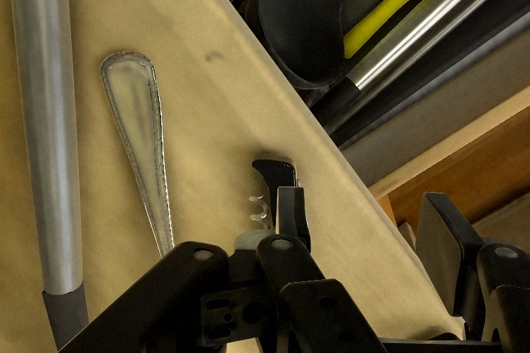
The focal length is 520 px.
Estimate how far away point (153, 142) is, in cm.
23.5
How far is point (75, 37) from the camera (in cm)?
22.7
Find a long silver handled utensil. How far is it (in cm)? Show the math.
Pixel: (431, 16)
Edges: (404, 17), (424, 39)
Size in pixels = √((424 - 404)² + (39 - 17)²) = 30 px
True size ≈ 2.0 cm
Depth = focal length × true size / size in pixels = 520 × 2.0 / 30 = 34.7 cm
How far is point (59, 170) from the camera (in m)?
0.221
